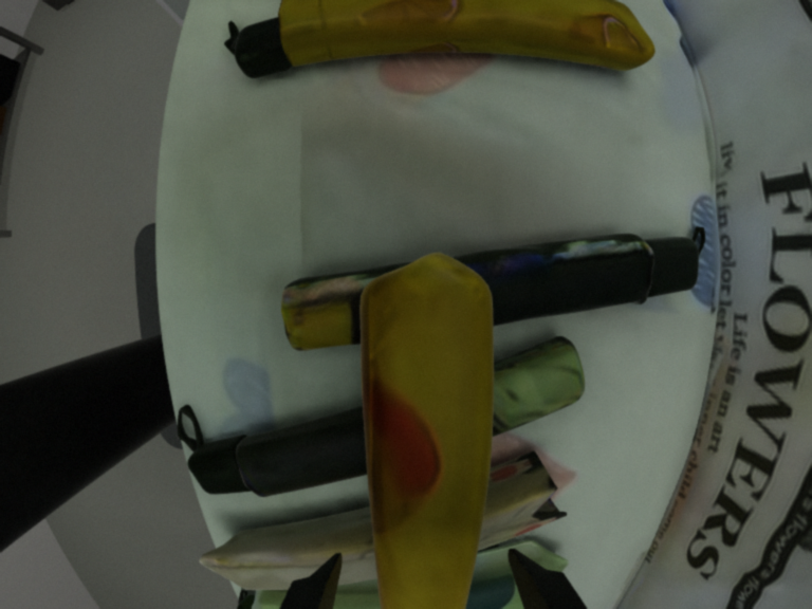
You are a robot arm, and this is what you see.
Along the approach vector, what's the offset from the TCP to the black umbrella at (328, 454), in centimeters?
4 cm

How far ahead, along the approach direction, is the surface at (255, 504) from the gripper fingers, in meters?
0.09 m

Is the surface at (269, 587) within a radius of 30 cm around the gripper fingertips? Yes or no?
yes

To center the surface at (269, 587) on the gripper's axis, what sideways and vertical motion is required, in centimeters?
left 10 cm; down 8 cm

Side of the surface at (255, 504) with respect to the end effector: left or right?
left

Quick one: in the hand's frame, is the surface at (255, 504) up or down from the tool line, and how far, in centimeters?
down 3 cm

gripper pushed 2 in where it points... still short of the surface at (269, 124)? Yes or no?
no

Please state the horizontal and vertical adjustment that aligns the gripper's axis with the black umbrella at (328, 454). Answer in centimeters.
left 5 cm; up 4 cm

